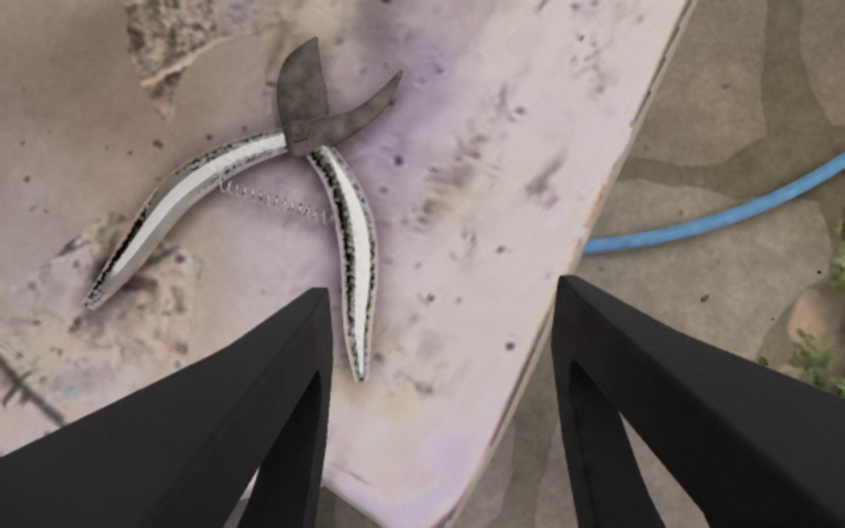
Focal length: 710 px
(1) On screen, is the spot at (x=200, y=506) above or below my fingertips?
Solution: Below
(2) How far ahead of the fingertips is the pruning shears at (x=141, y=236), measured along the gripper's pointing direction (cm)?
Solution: 17.6
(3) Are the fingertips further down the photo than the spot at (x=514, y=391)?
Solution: No
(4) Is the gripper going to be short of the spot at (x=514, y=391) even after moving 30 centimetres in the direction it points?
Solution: No
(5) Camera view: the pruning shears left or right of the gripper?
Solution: left
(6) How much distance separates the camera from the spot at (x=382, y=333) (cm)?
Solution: 32.1
